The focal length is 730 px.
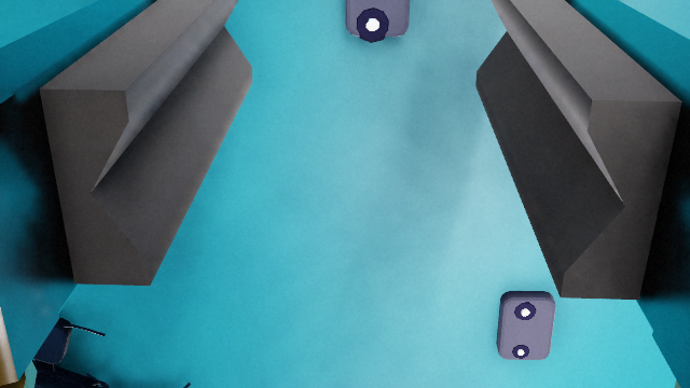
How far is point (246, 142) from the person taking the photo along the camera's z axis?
0.17 meters

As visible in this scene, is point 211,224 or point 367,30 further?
point 211,224

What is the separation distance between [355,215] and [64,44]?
106mm

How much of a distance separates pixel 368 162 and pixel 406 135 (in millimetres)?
11

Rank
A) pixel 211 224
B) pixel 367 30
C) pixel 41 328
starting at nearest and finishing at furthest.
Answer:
1. pixel 41 328
2. pixel 367 30
3. pixel 211 224

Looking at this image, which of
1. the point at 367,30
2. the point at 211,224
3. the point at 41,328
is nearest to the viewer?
the point at 41,328

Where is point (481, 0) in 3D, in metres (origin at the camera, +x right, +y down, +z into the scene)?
(0.028, -0.040, 0.150)

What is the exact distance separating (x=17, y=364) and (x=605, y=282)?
0.174 feet

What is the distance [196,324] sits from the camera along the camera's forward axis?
18.9cm

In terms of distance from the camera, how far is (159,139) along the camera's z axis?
0.280 feet

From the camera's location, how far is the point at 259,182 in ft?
0.56

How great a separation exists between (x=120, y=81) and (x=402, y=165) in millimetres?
107

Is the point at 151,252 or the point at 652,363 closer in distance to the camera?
the point at 151,252

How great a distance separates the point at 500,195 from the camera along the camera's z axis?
169mm

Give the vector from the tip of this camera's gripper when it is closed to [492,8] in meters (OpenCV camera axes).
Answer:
(0.027, -0.009, 0.023)

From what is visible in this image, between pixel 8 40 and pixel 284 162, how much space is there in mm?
65

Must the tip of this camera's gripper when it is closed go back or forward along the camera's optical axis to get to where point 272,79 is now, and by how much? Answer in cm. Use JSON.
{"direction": "forward", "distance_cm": 3.1}

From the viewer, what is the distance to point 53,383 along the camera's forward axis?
0.19m

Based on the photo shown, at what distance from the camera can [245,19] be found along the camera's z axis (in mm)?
154

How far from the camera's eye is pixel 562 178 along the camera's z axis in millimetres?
80

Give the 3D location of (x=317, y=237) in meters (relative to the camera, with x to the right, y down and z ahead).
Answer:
(-0.007, 0.010, 0.176)

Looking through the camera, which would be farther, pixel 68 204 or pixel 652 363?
pixel 652 363

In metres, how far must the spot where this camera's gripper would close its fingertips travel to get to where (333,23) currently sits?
0.03

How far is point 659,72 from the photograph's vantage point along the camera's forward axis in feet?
0.22

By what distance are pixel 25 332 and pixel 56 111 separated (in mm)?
19

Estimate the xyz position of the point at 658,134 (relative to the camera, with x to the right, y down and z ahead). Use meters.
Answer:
(0.027, -0.005, 0.063)

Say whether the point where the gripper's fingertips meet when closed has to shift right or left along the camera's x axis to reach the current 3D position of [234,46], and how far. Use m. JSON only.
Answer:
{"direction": "left", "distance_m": 0.023}
